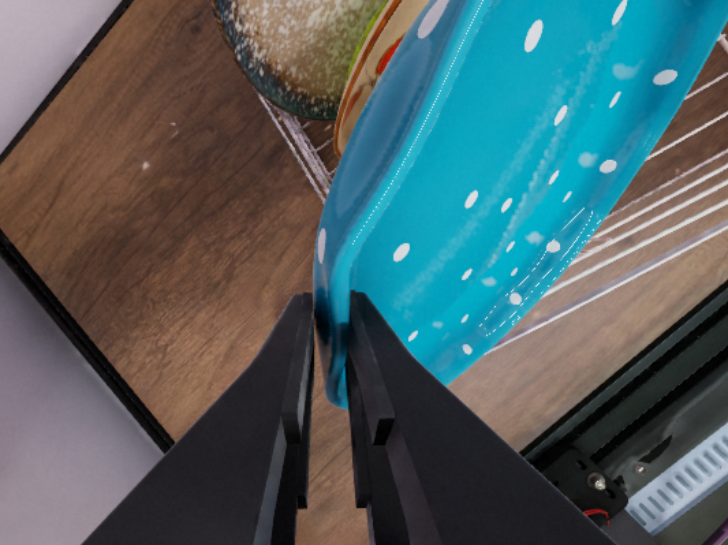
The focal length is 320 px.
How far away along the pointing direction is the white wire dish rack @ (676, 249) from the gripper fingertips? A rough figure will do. Around 11 centimeters to go.
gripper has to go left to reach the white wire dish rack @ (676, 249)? No.
